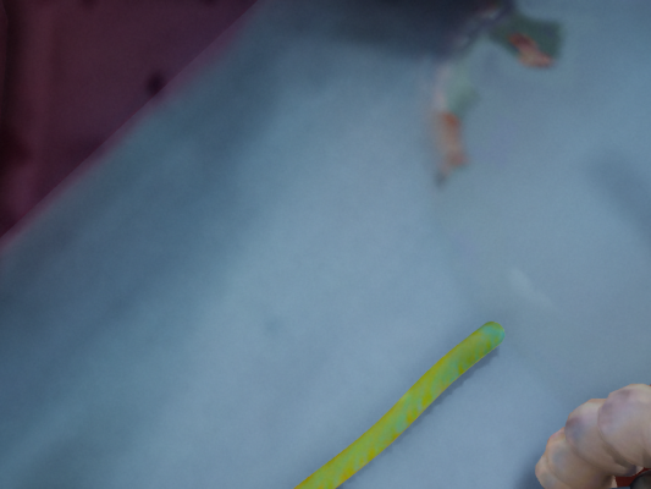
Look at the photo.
range the point at (x=608, y=471) to the yellow-green pipe cleaner scrap at (x=430, y=383) ... 37 mm
the point at (x=608, y=471) camera distance ... 98 mm
the yellow-green pipe cleaner scrap at (x=430, y=383) observed depth ... 126 mm
the point at (x=592, y=448) distance from viewpoint ... 97 mm
